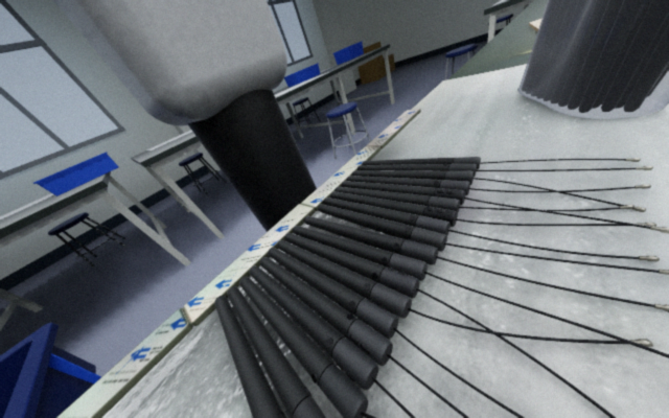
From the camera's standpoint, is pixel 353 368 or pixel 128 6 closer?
pixel 353 368

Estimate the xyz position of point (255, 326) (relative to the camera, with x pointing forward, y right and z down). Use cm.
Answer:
(10.4, -4.0, 6.0)

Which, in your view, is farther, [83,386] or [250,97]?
[83,386]

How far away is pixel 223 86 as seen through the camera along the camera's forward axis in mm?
225

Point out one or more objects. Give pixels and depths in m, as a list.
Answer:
- thin black cylinder [418, 189]: 0.145 m

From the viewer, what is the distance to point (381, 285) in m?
0.10

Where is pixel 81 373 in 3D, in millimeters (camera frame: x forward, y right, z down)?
(281, -352, 228)

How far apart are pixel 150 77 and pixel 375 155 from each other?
0.769 ft

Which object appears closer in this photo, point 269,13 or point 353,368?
point 353,368

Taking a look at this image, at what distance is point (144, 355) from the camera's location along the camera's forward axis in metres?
0.12

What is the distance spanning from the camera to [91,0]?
0.16 meters

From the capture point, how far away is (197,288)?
133.0 cm

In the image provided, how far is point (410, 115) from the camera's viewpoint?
0.927ft

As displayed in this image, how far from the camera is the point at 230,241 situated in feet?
5.39

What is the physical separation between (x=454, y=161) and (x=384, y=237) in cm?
9.2

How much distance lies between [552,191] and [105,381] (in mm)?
269

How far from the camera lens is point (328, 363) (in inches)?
3.19

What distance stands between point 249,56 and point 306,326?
283 mm
